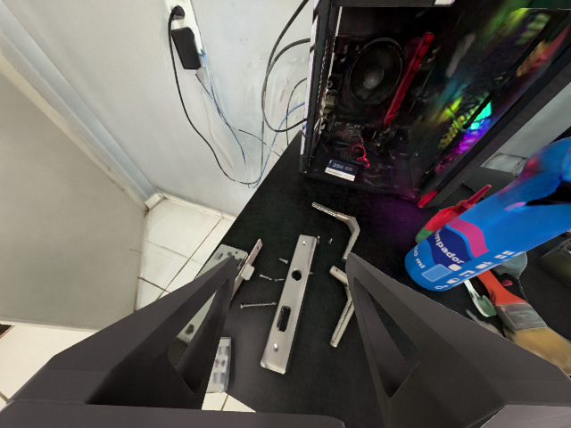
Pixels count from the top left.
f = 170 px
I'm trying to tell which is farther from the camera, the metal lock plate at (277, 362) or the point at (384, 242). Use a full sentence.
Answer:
Between the point at (384, 242) and the metal lock plate at (277, 362), the one that lies farther from the camera is the point at (384, 242).
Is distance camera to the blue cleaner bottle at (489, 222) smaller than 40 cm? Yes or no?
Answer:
Yes
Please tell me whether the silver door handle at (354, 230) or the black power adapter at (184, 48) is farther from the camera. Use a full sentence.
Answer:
Of the silver door handle at (354, 230) and the black power adapter at (184, 48), the one farther from the camera is the black power adapter.
